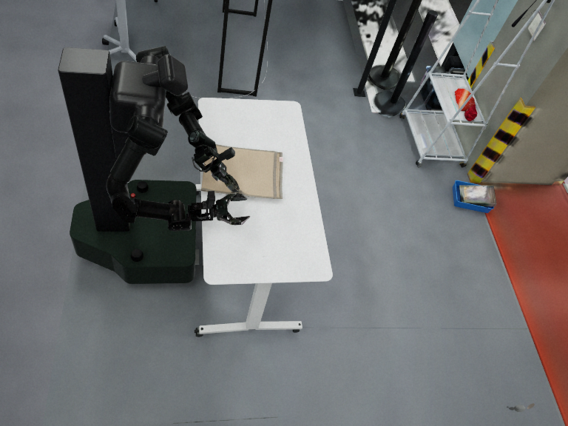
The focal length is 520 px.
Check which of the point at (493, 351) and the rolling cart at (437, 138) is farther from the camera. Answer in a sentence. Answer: Comparing how far the point at (493, 351) and the rolling cart at (437, 138) are from the camera, the farther is the rolling cart at (437, 138).
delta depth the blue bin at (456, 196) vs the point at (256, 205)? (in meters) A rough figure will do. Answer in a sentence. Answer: From the viewpoint, the blue bin at (456, 196) is farther than the point at (256, 205) by approximately 1.3m.
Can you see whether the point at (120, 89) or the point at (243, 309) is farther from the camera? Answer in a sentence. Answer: From the camera's viewpoint, the farther of the point at (120, 89) and the point at (243, 309) is the point at (243, 309).
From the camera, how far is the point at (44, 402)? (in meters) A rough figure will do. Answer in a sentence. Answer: In camera coordinates, the point at (44, 402) has a depth of 2.6m.
